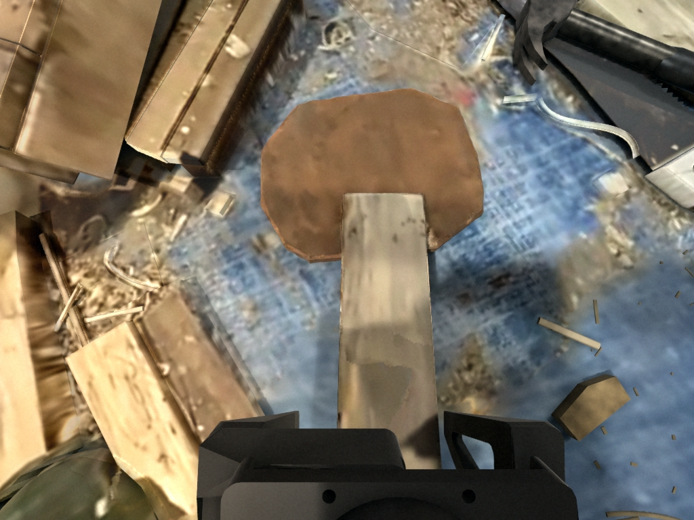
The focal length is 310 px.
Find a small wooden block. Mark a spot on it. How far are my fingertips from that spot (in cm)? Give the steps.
Where the fingertips would meet: pixel (371, 421), depth ≈ 19.0 cm
Small wooden block: pixel (600, 396), depth ≈ 24.1 cm
Forward = object depth - fingertip depth = 24.1 - 19.0 = 5.1 cm
Right of the fingertips ≈ 18.1 cm
Down from the fingertips ≈ 0.7 cm
Straight-line distance = sqrt(forward^2 + right^2 + down^2) = sqrt(5.1^2 + 18.1^2 + 0.7^2) = 18.8 cm
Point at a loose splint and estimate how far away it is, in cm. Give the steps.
Position in the image: (586, 340)
Edge pixels: (538, 320), (599, 346)
Size in the image = sqrt((599 - 538)^2 + (346 - 320)^2) = 66 px
True size ≈ 5.2 cm
Distance = focal length * true size / size in the image = 310 * 5.2 / 66 = 24.4 cm
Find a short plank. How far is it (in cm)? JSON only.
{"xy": [146, 408], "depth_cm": 23.3}
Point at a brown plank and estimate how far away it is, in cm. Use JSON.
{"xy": [183, 334], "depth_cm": 25.0}
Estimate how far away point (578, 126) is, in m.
0.29
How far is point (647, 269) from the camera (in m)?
0.27
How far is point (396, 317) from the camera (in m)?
0.22
